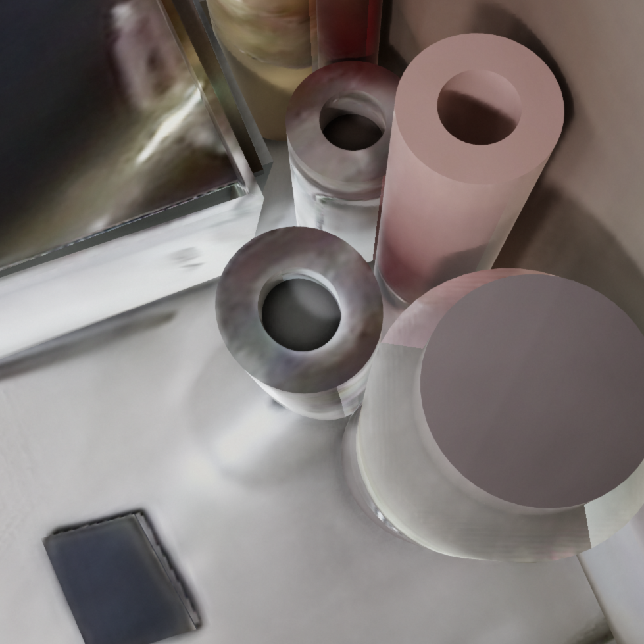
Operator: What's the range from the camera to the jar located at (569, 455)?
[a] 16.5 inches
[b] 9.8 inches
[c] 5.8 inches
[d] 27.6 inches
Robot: [c] 5.8 inches
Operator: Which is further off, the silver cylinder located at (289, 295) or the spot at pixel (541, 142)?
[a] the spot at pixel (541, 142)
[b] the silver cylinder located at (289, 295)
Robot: [b] the silver cylinder located at (289, 295)
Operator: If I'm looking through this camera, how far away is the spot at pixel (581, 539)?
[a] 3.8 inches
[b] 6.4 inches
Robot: [b] 6.4 inches
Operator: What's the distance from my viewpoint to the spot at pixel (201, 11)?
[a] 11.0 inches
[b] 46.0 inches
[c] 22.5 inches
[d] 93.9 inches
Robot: [a] 11.0 inches
